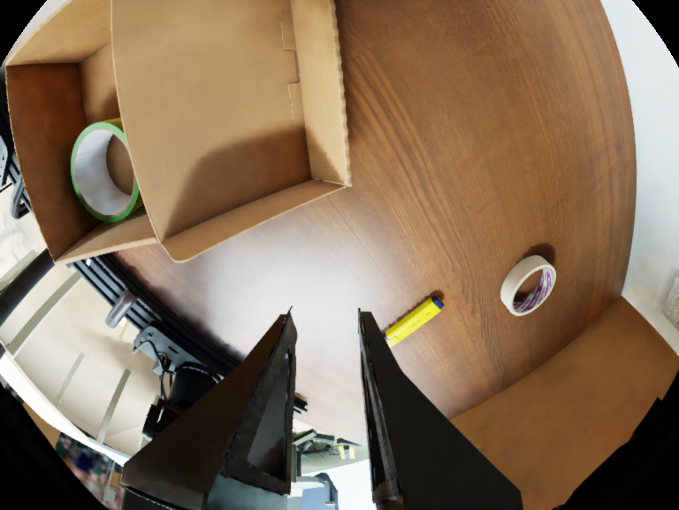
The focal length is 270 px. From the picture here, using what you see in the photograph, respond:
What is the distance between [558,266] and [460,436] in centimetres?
42.5

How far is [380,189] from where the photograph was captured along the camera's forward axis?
9.58 inches

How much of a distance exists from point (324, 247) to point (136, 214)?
18.9 cm

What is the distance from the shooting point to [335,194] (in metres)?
0.242

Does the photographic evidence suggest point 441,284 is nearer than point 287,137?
No

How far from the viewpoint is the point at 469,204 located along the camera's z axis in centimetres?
25.7

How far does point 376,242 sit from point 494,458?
0.580 meters

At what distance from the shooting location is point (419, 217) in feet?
0.857

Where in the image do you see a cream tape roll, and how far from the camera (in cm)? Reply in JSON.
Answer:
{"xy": [522, 308], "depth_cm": 33.1}

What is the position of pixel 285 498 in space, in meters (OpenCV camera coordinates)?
(-0.019, 0.087, 0.066)

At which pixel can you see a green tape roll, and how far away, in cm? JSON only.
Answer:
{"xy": [95, 144], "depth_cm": 16.0}

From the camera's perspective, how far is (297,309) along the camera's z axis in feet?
1.013

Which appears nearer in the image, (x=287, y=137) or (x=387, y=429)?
(x=387, y=429)

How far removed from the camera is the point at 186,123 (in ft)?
0.430

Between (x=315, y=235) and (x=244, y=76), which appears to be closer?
(x=244, y=76)

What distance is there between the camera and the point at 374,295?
308mm

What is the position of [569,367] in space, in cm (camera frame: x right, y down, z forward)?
(54.8, 26.6, 42.8)

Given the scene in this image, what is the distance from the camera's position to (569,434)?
0.323m

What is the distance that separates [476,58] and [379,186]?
163 millimetres

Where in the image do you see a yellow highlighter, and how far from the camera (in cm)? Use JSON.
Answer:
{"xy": [409, 327], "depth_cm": 32.3}
